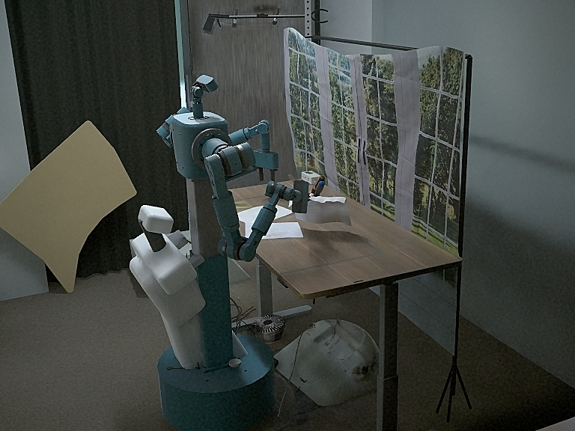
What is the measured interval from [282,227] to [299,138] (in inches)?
39.43

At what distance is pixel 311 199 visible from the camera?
3184mm

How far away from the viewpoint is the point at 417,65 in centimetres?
298.6

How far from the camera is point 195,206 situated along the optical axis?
119.90 inches

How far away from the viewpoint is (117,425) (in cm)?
337.1

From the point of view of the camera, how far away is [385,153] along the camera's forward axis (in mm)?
3368

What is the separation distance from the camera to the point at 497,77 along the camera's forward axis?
3.703m

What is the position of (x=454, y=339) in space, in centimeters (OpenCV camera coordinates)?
(73.0, 54.3, 308.2)

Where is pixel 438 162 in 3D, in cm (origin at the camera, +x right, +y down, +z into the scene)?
(64.6, -22.6, 300.8)

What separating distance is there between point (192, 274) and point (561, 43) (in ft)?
6.564

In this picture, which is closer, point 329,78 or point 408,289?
point 408,289

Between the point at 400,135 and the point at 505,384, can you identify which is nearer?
the point at 400,135

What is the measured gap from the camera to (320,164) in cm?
405.5

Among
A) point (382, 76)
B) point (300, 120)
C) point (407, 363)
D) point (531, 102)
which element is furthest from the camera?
point (300, 120)

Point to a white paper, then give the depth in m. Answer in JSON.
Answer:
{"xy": [327, 211], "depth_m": 3.274}

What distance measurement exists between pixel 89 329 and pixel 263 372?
1.532 meters

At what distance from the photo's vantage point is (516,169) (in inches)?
144.84

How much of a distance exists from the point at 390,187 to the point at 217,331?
1070 millimetres
